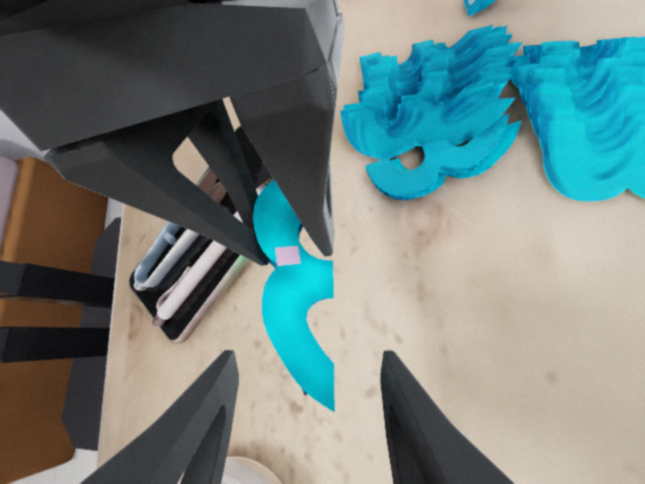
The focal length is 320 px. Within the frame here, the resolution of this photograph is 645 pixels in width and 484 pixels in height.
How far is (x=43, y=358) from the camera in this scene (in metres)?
0.502

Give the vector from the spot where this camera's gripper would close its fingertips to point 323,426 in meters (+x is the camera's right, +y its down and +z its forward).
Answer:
(0.005, 0.074, 0.094)

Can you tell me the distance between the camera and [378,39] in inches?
10.31

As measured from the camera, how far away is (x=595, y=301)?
172mm

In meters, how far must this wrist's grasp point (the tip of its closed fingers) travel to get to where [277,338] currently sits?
0.018

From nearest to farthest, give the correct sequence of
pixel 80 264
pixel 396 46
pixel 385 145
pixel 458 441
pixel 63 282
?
pixel 458 441 < pixel 385 145 < pixel 396 46 < pixel 63 282 < pixel 80 264

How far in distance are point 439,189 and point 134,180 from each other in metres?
0.184

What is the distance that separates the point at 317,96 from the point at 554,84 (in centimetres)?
20.3

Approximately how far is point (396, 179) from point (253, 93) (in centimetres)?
16.8

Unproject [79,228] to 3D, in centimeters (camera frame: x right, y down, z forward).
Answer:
(-90.7, -5.1, 119.4)

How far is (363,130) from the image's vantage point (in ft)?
0.749

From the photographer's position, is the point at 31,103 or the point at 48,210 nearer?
the point at 31,103

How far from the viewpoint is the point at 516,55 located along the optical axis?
8.77 inches

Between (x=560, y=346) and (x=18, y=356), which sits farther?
(x=18, y=356)

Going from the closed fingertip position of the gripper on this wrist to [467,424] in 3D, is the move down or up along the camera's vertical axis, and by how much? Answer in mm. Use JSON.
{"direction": "down", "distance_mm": 60}

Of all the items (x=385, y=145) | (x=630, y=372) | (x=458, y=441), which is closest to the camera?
(x=458, y=441)

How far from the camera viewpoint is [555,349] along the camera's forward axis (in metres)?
0.172

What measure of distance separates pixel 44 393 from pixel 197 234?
46.66 inches

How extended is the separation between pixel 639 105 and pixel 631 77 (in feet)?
0.055

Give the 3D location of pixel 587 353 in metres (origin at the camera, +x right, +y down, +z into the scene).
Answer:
(0.138, 0.058, 0.168)

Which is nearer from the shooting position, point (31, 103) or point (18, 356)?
point (31, 103)

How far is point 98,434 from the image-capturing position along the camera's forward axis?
779 millimetres

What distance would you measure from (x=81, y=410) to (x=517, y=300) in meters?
1.037

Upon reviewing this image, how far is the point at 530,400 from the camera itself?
169 mm

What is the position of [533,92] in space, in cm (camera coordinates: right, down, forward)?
(12.9, -9.2, 19.6)

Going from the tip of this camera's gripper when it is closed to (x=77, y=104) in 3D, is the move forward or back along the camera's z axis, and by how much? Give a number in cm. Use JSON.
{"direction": "back", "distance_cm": 3.7}

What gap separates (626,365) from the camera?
16.2 cm
